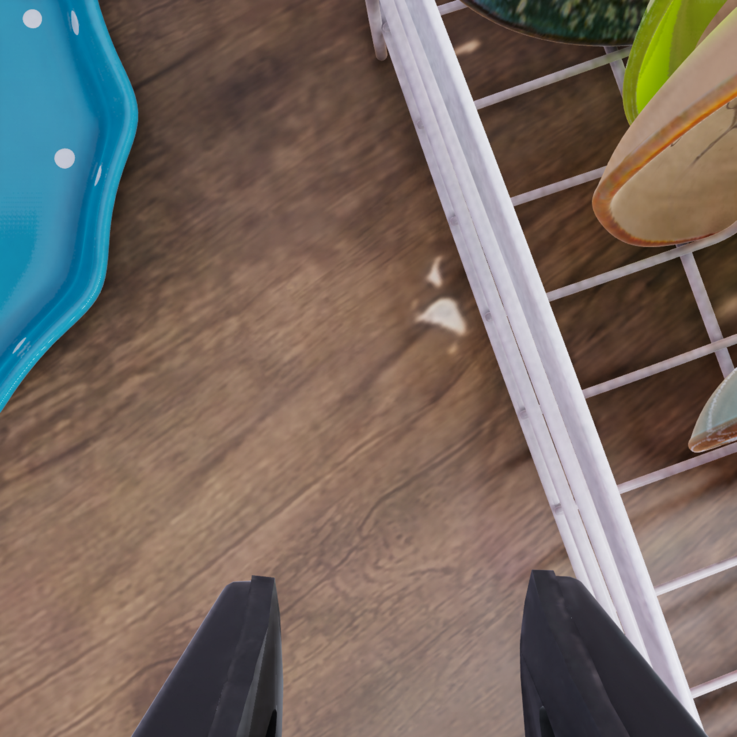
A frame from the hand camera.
Question: Quick one: depth of the white wire dish rack seen at (409, 35) (cm)? Just the number.
Answer: 18.9

Question: What's the range from the camera to the surface at (366, 146) (cm)? Just the number.
Answer: 26.9

Question: The surface at (513, 430) and the surface at (226, 709): which of them is farther from the lens?
Answer: surface at (513, 430)

Question: If I'm looking through this camera, how far away is the surface at (208, 87) (cm)? Just the number.
Answer: 26.5

Question: how far away is the surface at (468, 111) from the camera in this shot
In cm, please. Just the number.
Answer: 15.0

